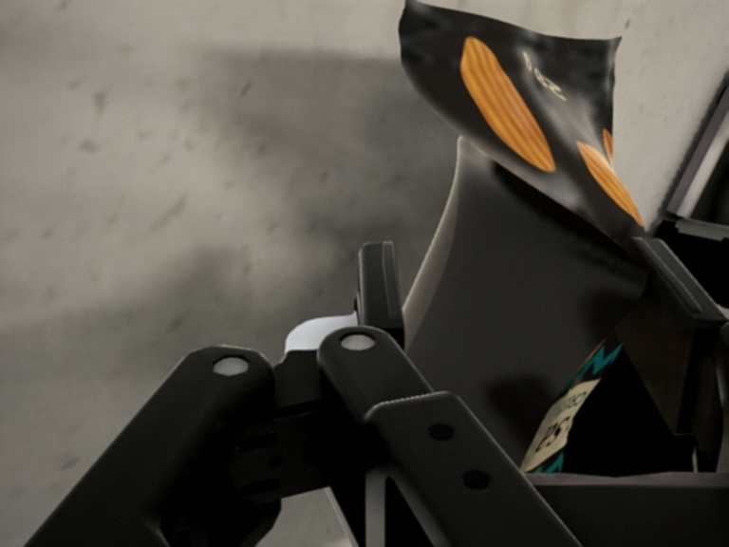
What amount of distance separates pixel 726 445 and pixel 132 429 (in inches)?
3.01

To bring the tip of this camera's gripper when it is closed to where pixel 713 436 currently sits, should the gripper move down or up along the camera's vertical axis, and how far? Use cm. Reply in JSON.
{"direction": "down", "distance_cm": 2.4}

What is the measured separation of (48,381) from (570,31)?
195mm

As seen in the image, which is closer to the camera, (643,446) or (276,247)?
(276,247)

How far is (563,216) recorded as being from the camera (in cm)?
16.5

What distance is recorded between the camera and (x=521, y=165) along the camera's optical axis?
156 mm

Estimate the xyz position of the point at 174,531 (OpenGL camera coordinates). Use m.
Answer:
(-0.022, -0.030, -0.096)

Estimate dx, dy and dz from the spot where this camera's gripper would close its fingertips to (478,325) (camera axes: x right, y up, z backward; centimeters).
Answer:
(-0.5, -1.0, -0.5)

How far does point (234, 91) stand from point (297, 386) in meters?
0.085

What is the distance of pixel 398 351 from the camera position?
12.1cm

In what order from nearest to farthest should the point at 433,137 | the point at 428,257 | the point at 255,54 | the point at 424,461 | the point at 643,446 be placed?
the point at 424,461 < the point at 255,54 < the point at 428,257 < the point at 433,137 < the point at 643,446

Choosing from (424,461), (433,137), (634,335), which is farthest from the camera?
(433,137)

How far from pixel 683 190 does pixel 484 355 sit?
10.26 inches

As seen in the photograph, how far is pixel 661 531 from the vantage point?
92 millimetres

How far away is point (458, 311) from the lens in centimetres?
18.5

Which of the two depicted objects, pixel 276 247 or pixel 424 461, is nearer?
pixel 424 461

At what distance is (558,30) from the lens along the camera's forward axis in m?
0.270

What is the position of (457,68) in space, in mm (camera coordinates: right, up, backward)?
(17, 38, -155)

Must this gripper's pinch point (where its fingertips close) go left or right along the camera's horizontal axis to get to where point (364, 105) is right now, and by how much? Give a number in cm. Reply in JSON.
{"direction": "left", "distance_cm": 2.9}

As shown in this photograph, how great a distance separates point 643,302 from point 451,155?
4.29 inches

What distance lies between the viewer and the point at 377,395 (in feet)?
0.362

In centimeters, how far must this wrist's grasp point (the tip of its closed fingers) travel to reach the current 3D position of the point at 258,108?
6.8

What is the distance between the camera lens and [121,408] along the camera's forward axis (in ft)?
0.652

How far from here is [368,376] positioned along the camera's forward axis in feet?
0.376

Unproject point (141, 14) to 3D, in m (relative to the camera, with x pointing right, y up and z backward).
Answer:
(-0.042, 0.049, -0.159)

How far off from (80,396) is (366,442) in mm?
104

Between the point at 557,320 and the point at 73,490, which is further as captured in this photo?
the point at 557,320
